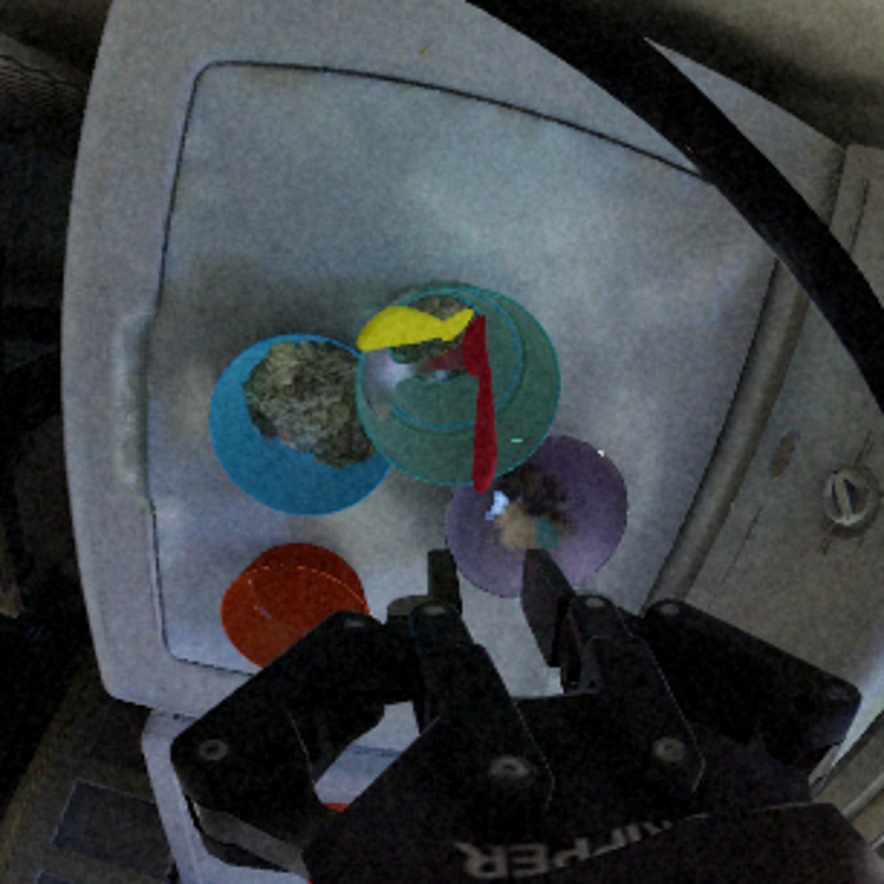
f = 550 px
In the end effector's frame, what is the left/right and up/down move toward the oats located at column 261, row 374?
0.115 metres to the left and 0.052 metres up
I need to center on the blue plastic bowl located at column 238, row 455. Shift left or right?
left
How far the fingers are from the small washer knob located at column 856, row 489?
0.312 metres
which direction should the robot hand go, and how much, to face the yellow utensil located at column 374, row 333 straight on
0.035 metres to the left and 0.075 metres up
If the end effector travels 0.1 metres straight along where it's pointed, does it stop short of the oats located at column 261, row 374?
yes
